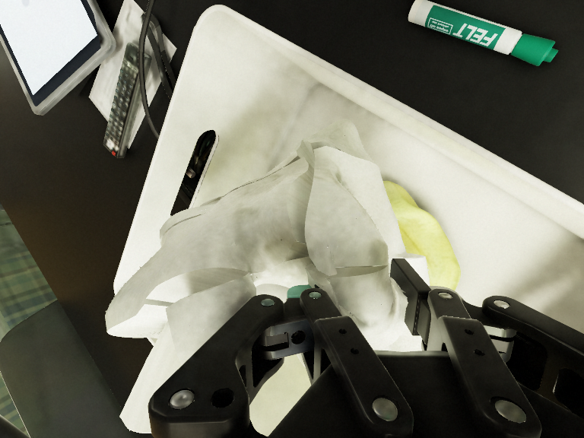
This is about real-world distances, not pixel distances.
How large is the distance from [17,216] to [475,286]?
3.291ft

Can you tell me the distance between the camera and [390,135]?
0.318 metres

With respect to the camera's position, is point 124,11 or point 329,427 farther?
point 124,11

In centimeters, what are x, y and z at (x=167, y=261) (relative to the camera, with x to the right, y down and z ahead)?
(-6.0, 2.0, 15.1)

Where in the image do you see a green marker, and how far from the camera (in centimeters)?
[464,23], 26.1 centimeters

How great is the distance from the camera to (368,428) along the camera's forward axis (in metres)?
0.066

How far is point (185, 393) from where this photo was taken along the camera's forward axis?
77 millimetres

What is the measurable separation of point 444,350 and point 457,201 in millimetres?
235

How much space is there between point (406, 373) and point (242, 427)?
1.79 inches

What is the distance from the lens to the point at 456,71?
28.5 centimetres

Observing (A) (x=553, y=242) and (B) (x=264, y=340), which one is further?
(A) (x=553, y=242)

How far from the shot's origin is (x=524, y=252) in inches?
11.04

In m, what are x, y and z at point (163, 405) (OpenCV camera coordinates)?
(-0.030, 0.044, 0.073)

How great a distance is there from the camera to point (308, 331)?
4.68 inches

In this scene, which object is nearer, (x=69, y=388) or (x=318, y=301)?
(x=318, y=301)

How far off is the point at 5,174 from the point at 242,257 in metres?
0.947

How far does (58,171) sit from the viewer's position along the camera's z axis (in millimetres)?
657

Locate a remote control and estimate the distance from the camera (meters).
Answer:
[122,107], 0.491 meters

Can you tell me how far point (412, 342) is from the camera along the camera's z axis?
0.658 feet
